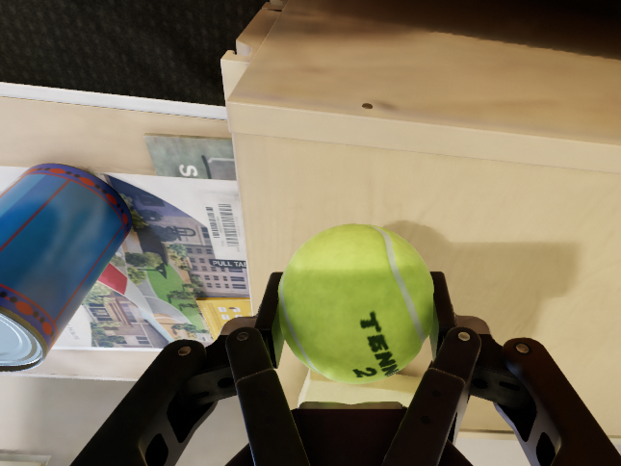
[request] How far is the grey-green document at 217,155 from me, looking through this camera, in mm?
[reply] The depth is 281 millimetres.
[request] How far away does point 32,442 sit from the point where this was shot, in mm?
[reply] The camera is 544 millimetres from point 32,442.
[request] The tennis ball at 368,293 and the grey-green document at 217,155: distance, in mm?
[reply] Straight line: 180 millimetres.
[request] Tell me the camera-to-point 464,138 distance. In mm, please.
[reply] Close to 212 millimetres.
